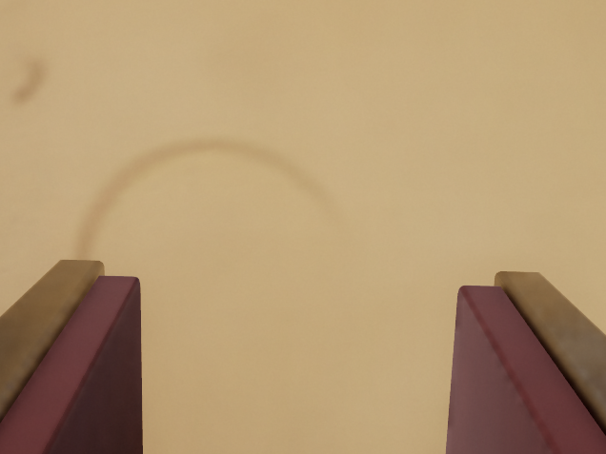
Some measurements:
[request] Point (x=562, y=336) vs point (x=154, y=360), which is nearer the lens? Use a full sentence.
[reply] Comparing point (x=562, y=336) and point (x=154, y=360), the smaller distance from the camera belongs to point (x=562, y=336).
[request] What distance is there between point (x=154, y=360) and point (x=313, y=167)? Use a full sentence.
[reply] The distance of point (x=154, y=360) from point (x=313, y=167) is about 4.4 centimeters.
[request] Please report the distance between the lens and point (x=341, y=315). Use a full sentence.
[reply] The camera is separated from point (x=341, y=315) by 16.4 centimeters.
